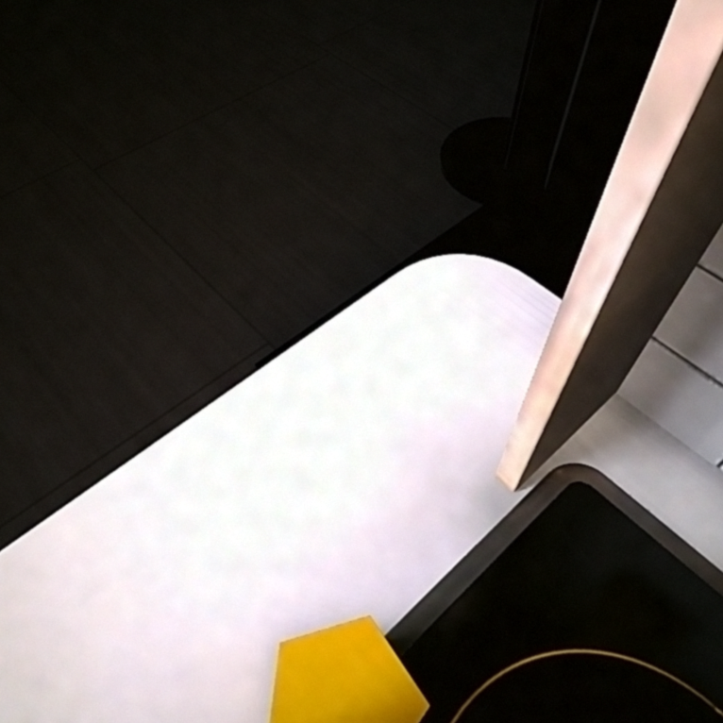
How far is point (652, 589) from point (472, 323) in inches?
4.89

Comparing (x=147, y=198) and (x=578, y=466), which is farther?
(x=147, y=198)

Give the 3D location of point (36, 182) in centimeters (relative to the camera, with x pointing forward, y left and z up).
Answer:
(117.0, 61.3, 33.7)

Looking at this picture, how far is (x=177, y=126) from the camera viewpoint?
1.265 metres

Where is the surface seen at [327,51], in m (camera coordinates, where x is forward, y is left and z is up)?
(1.419, 0.079, 0.709)

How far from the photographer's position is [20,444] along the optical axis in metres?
0.860

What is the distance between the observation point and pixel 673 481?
23.1 centimetres

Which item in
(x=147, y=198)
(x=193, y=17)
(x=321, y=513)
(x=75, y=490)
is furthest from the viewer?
(x=193, y=17)

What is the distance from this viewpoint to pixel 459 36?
4.764 ft

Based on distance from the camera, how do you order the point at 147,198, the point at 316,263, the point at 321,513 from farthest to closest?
the point at 147,198
the point at 316,263
the point at 321,513

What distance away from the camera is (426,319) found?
0.902 ft

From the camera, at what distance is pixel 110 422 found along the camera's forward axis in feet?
2.883

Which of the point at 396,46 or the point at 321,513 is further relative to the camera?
the point at 396,46

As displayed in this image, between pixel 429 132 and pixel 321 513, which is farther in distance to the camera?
pixel 429 132

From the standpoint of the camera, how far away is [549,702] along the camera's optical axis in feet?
0.614

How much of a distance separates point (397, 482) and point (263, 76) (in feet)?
4.378

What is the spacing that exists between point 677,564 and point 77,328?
3.114 feet

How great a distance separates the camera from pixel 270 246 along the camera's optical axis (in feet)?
3.514

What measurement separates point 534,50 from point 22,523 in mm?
1005

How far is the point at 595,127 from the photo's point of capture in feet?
3.354

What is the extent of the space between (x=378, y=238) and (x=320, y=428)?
87.2cm

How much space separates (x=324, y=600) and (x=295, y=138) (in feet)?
3.821

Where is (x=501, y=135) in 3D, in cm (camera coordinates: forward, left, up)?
(122.2, -27.6, 44.5)
